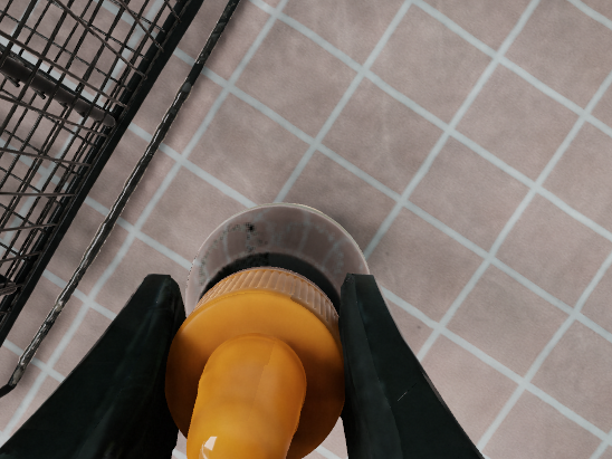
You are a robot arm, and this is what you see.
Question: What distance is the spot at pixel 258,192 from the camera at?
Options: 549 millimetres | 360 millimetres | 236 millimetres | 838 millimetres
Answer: 236 millimetres

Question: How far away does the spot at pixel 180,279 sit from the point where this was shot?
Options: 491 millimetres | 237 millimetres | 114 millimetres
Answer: 237 millimetres

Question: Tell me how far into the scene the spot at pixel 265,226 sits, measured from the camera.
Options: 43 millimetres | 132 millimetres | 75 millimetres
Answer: 132 millimetres

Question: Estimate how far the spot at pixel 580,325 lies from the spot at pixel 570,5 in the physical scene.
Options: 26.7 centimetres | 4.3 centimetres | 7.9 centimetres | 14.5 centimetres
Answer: 14.5 centimetres

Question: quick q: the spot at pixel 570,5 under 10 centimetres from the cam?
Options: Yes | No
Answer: No

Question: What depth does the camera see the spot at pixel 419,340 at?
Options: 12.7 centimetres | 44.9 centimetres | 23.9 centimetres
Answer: 23.9 centimetres

